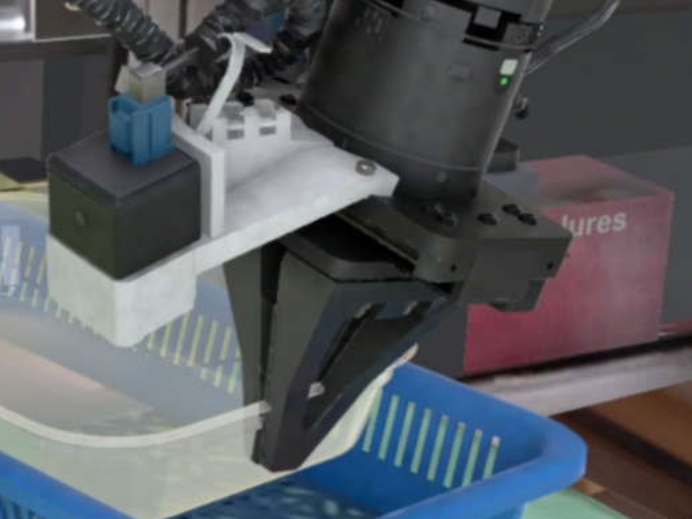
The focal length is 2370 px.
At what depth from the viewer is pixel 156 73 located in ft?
1.923

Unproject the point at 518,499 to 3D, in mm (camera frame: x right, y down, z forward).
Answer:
(50, 69, 681)

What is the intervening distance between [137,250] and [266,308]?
84mm

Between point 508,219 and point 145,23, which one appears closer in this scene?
point 145,23

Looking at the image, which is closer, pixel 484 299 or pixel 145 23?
pixel 145 23

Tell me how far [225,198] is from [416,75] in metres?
0.063

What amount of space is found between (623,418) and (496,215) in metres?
0.762

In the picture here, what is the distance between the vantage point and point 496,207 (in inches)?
26.37

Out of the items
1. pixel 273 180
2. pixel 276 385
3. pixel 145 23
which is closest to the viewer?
pixel 145 23

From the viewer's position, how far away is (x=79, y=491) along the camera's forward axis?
65.4cm

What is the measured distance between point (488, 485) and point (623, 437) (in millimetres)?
713

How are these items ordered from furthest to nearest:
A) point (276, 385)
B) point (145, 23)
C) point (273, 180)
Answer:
1. point (276, 385)
2. point (273, 180)
3. point (145, 23)

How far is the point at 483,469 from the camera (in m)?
0.737

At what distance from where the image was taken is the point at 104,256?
1.955ft

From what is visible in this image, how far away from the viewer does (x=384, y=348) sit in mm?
695

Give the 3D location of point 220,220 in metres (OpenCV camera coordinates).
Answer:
(-0.032, -0.010, 0.612)

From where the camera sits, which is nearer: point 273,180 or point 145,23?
point 145,23

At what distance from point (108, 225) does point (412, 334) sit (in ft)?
0.445

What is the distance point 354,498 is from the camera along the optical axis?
771 millimetres

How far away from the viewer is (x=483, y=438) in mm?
737

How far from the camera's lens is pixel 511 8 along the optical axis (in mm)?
638

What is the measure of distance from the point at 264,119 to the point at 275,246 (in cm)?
5.1

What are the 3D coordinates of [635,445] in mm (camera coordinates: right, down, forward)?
(167, 107, 1367)
